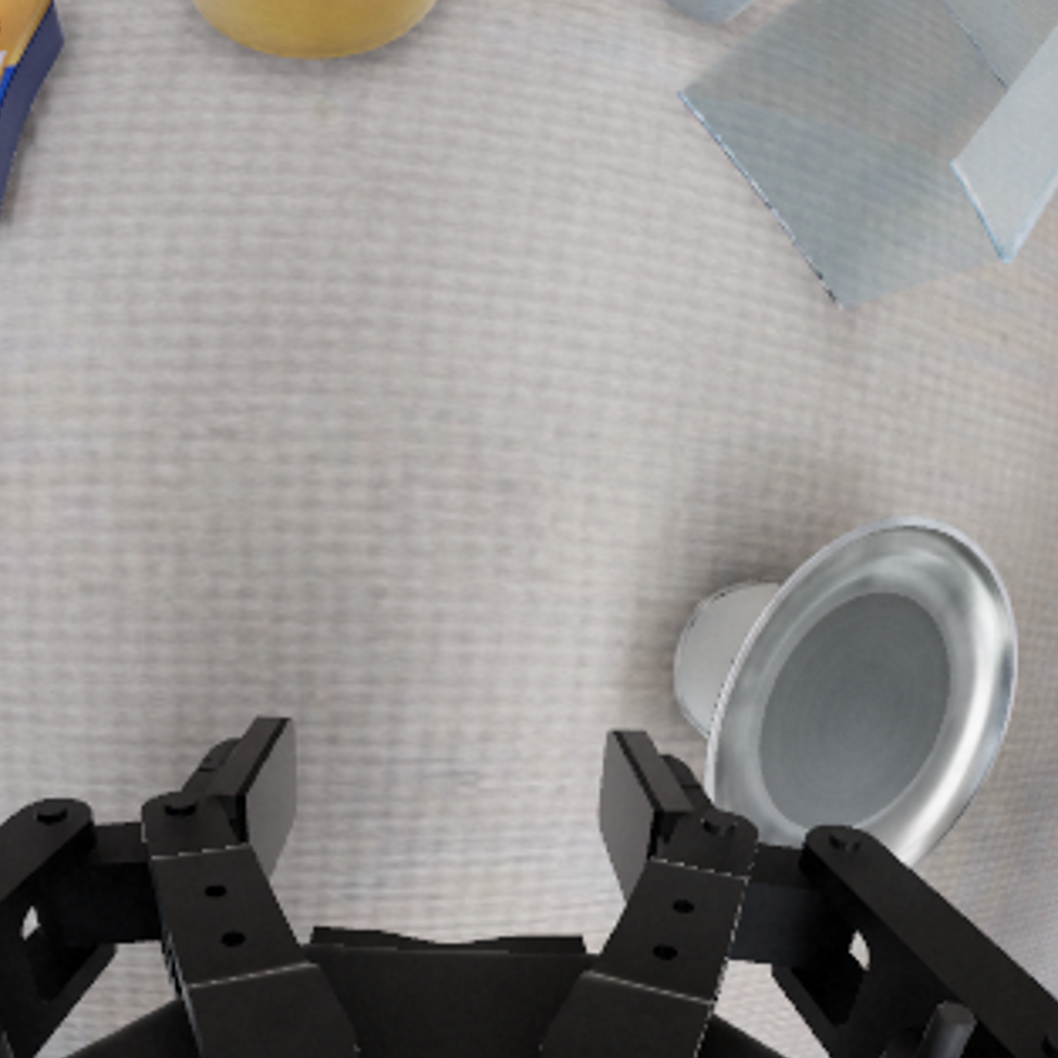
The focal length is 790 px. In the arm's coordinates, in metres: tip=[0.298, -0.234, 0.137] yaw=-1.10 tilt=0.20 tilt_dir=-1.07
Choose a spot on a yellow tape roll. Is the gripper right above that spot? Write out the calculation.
Yellow tape roll: at (335, 18)
Where the gripper would land: (376, 614)
Gap right in the image ≈ -0.025 m
Gap up in the image ≈ 0.199 m
Image right, in the arm's axes = (cos(yaw), sin(yaw)) = (cos(-1.10), sin(-1.10)) = (0.454, -0.891)
Image up, in the arm's axes = (-sin(yaw), cos(yaw)) = (0.891, 0.454)
Move = gap right × image right + gap up × image up = -0.025 × (0.454, -0.891) + 0.199 × (0.891, 0.454) = (0.166, 0.113) m
Target = tip + move = (0.298, -0.234) + (0.166, 0.113) = (0.464, -0.121) m
Distance to move = √(0.166² + 0.113²) = 0.201 m
Lined up (within 0.02 m)? 0.201 ≥ 0.02, so no
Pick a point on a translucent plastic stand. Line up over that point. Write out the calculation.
Translucent plastic stand: at (877, 109)
Where the gripper would land: (376, 614)
Gap right in the image ≈ 0.147 m
Gap up in the image ≈ 0.185 m
Image right, in the arm's axes = (cos(yaw), sin(yaw)) = (cos(-1.10), sin(-1.10)) = (0.454, -0.891)
Image up, in the arm's axes = (-sin(yaw), cos(yaw)) = (0.891, 0.454)
Move = gap right × image right + gap up × image up = 0.147 × (0.454, -0.891) + 0.185 × (0.891, 0.454) = (0.232, -0.047) m
Target = tip + move = (0.298, -0.234) + (0.232, -0.047) = (0.530, -0.281) m
Distance to move = √(0.232² + (-0.047)²) = 0.237 m
Lined up to begin with (within 0.02 m)? 0.237 ≥ 0.02, so no
